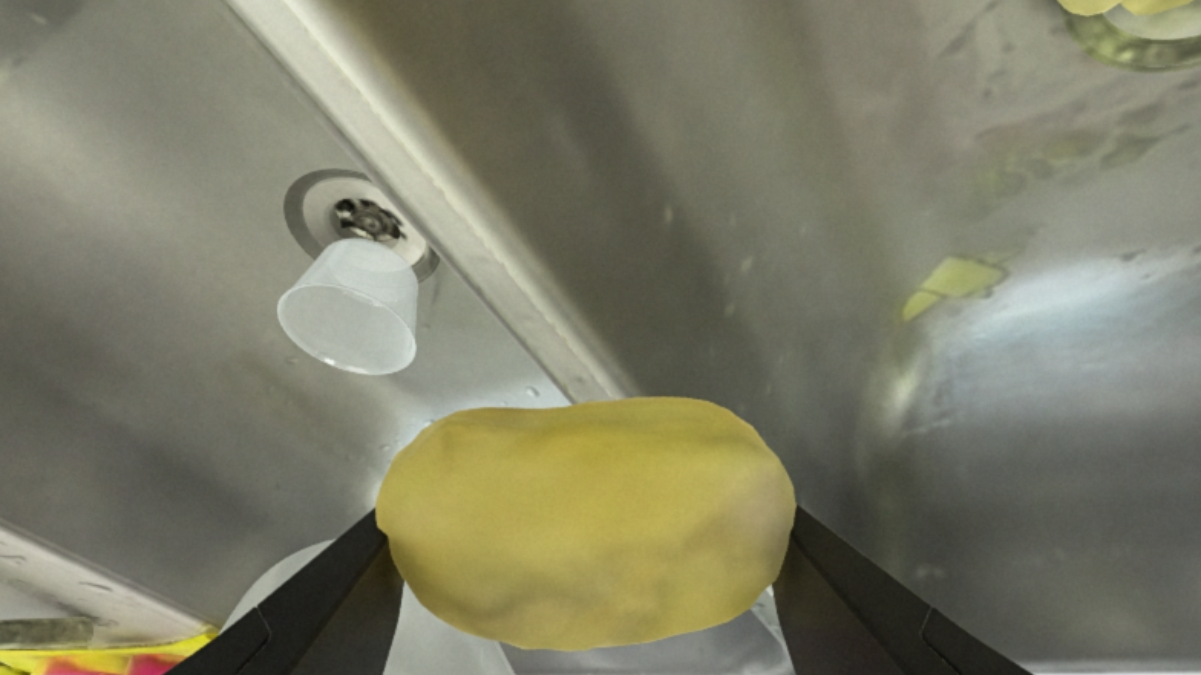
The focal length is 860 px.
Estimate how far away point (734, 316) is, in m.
0.311
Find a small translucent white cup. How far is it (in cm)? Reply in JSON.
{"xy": [337, 308], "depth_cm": 45.3}
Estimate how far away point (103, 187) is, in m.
0.416
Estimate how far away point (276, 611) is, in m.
0.111
